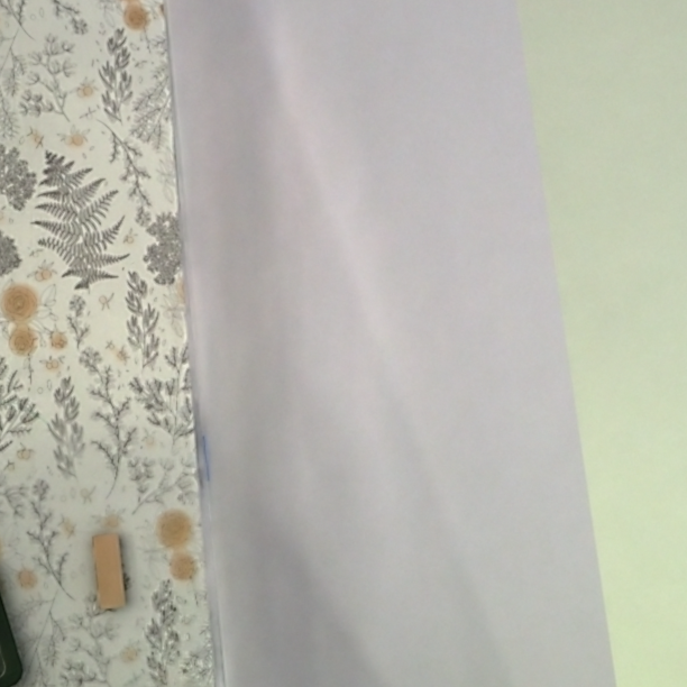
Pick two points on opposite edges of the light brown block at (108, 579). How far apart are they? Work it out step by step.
Physical span ≈ 7.6 cm
Opposite edges: (104, 534), (112, 608)
Span in the image = √((112 - 104)² + (608 - 534)²) = 74 px
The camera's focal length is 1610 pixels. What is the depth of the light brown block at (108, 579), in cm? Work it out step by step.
Distance = focal length · physical span / span in the image = 1610 · 7.6 / 74 = 165.4 cm
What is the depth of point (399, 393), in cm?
110.4
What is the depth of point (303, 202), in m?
1.313
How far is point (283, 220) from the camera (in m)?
1.378
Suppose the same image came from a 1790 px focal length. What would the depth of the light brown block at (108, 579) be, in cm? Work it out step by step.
Distance = focal length · physical span / span in the image = 1790 · 7.6 / 74 = 183.8 cm
